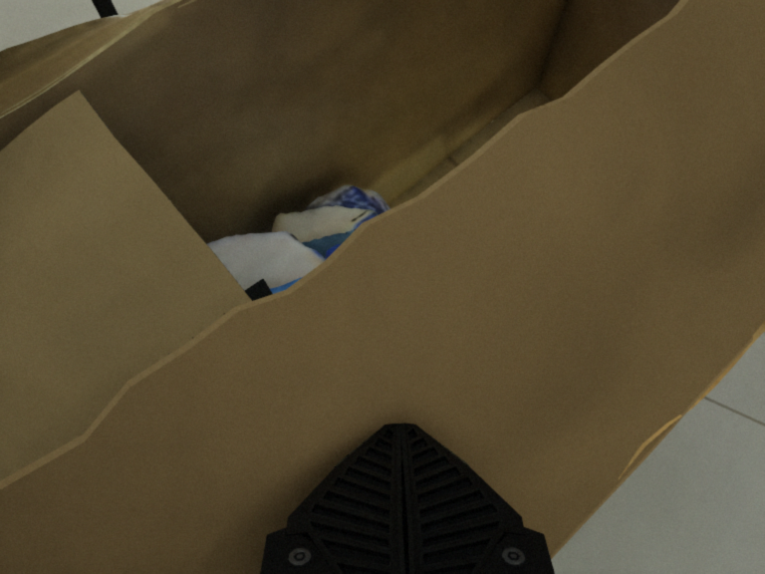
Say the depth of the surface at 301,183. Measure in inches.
21.0
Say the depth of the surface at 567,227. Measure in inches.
7.0
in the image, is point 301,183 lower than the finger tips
no
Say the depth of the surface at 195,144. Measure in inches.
17.2
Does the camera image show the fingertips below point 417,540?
no
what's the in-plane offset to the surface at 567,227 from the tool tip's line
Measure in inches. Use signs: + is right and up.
[2.0, 2.4]
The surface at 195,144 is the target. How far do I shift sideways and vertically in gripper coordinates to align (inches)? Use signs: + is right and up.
[-5.6, 2.1]
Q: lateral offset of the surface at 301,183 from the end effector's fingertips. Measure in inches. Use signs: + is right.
-3.1
